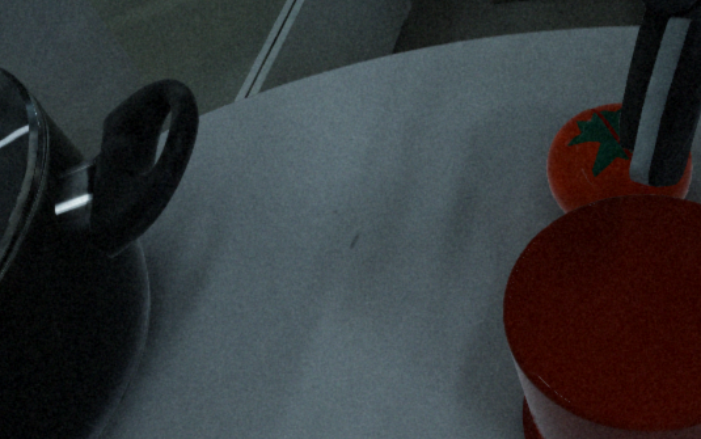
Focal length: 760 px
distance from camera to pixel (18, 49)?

Approximately 787 millimeters.

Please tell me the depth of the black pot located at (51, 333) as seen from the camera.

Approximately 311 millimeters.

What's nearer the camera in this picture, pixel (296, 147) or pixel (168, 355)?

Pixel (168, 355).

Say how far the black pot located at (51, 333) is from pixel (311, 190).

Approximately 159 millimeters.

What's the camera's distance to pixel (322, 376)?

Approximately 340 millimeters.

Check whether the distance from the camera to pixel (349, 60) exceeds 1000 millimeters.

Yep.

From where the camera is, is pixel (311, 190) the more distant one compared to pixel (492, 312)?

Yep.

